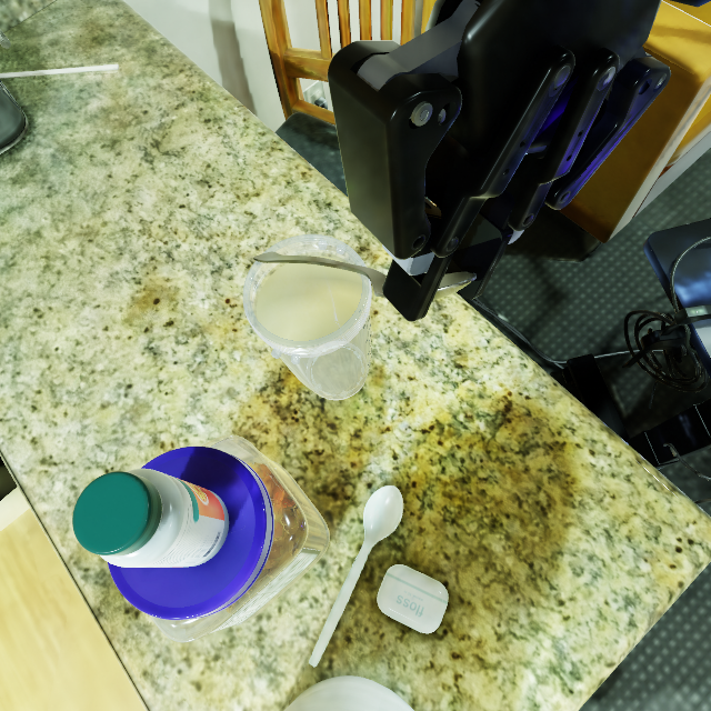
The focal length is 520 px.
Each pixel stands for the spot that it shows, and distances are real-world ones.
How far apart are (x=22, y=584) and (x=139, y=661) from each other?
0.731 feet

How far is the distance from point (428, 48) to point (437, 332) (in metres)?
0.457

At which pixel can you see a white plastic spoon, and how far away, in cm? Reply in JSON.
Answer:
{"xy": [388, 518], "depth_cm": 50.5}

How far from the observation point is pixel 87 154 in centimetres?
72.7

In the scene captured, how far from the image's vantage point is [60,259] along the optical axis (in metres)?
0.665

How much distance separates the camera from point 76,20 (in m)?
0.838

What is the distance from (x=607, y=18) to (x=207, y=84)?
735 millimetres

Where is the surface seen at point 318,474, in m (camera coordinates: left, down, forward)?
(0.038, 0.121, 0.531)

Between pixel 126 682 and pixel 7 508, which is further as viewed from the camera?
pixel 7 508

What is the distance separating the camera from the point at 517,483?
0.508 m

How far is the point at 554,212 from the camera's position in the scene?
1.744m

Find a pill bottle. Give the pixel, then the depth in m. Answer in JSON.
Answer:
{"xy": [181, 541], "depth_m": 0.283}

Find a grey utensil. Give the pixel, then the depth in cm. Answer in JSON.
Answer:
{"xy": [268, 258], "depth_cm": 33.3}

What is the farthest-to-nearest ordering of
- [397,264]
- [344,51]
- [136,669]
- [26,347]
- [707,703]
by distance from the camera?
[707,703] → [26,347] → [136,669] → [397,264] → [344,51]

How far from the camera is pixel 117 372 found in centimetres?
59.7

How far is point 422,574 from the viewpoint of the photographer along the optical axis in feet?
1.550

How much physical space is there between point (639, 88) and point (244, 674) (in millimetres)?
517

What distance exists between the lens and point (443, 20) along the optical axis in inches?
5.20

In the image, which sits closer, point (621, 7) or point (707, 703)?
point (621, 7)

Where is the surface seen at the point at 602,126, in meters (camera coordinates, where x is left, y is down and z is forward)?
(-0.092, -0.086, 0.195)

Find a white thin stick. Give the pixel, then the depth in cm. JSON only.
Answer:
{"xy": [16, 74], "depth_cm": 79.7}
